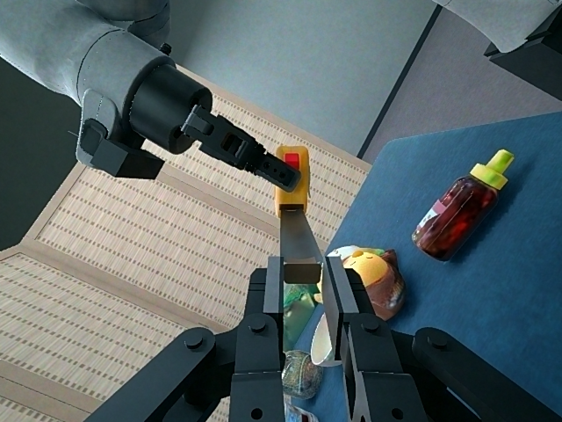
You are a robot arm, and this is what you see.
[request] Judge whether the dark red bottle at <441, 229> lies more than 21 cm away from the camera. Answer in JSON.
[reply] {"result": true}
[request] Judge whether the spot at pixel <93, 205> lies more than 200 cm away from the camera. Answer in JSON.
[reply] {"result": false}
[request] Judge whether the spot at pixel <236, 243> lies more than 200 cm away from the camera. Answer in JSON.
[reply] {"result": false}
